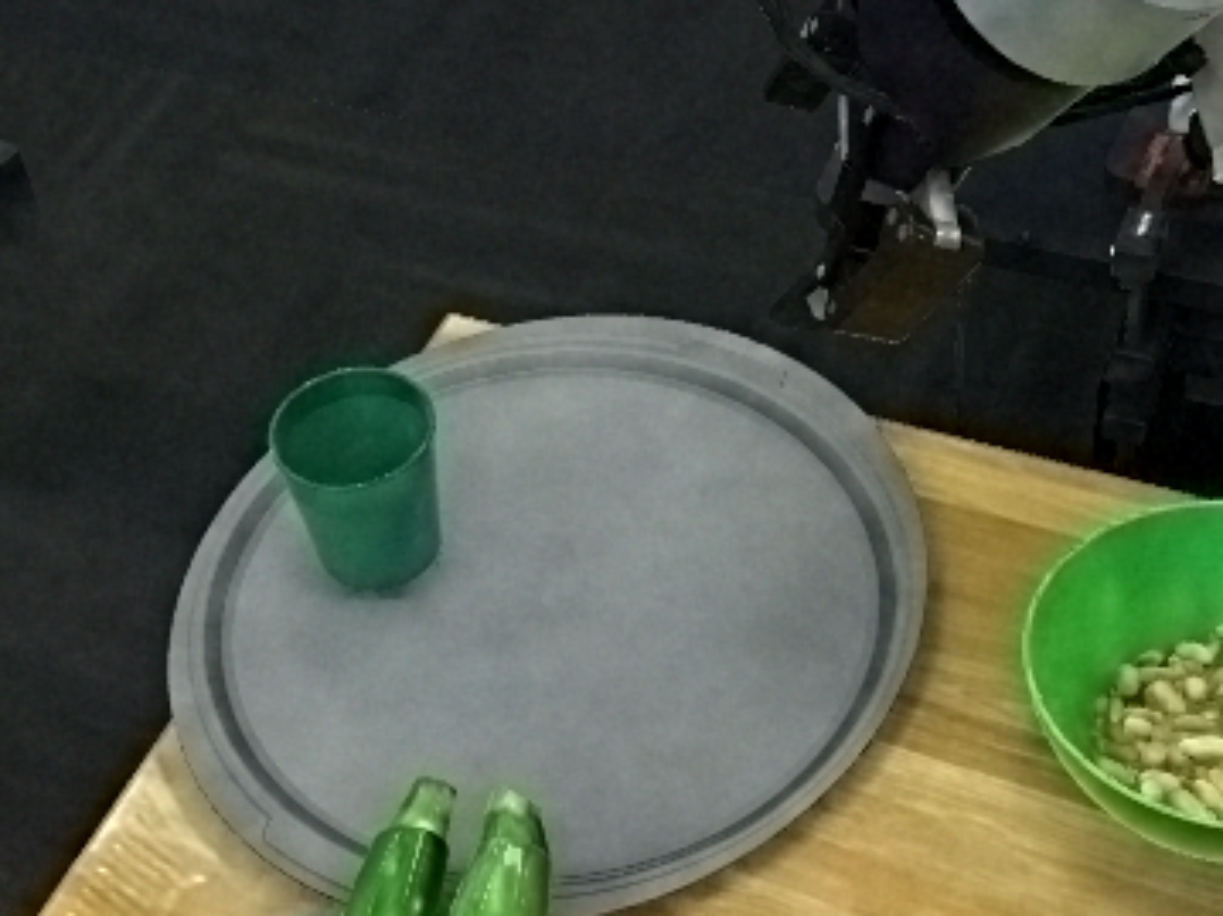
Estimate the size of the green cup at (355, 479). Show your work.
Physical size ≈ 10.0 cm
Edges: (348, 368), (362, 588)
Apparent size = √((362 − 348)² + (588 − 368)²) = 220 px
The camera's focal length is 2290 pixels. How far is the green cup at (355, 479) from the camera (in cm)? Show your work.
Depth = focal length × physical size ÷ apparent size = 2290 × 10.0 ÷ 220 = 104.1 cm
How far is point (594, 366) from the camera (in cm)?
112.3
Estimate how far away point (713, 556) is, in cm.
102.8
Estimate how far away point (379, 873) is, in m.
0.885
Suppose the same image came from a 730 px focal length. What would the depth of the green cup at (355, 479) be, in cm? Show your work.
Depth = focal length × physical size ÷ apparent size = 730 × 10.0 ÷ 220 = 33.2 cm
